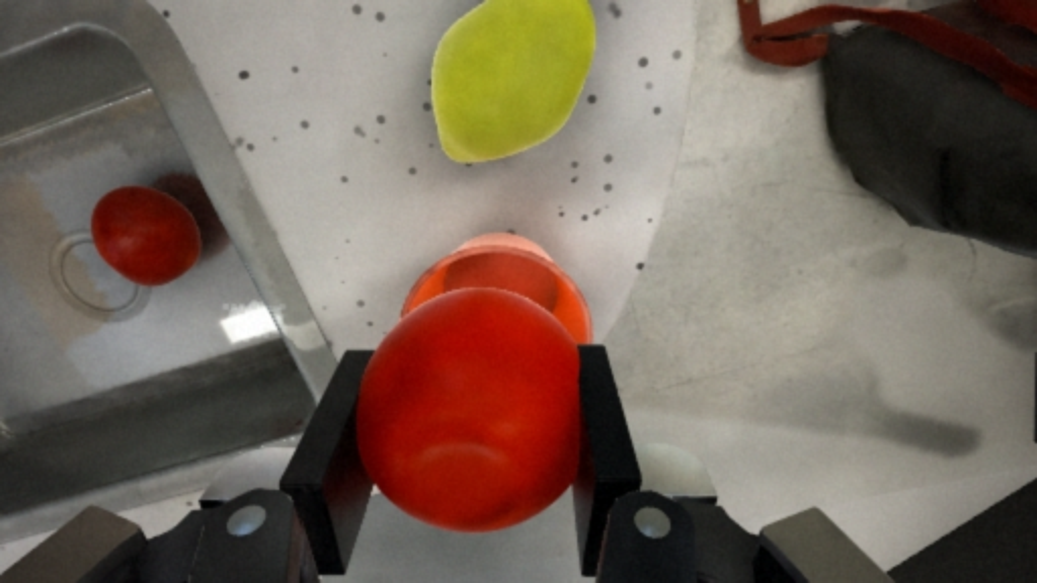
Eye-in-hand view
More than 1.5 centimetres wide: is that true of the red tomato at pixel x=511, y=411?
yes

Need to know the nearer one: the yellow lemon at pixel x=517, y=81 or the red tomato at pixel x=511, y=411. Answer in a sentence.
That would be the red tomato.

Distance of the yellow lemon at pixel x=517, y=81 relative to the red tomato at pixel x=511, y=411? Tell me briefly.
Looks like 9.1 centimetres.

